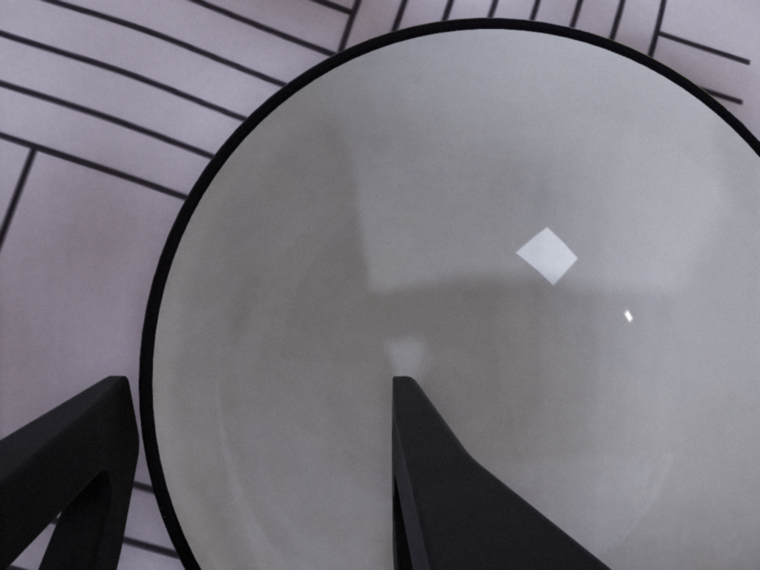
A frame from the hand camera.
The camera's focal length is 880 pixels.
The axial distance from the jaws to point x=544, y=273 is 5.5 cm.
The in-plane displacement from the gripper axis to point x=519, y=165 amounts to 4.6 cm right and 1.5 cm up.
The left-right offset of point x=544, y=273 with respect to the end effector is 5.3 cm right.
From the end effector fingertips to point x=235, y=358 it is 3.0 cm.
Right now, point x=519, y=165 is 7.7 cm from the gripper tips.
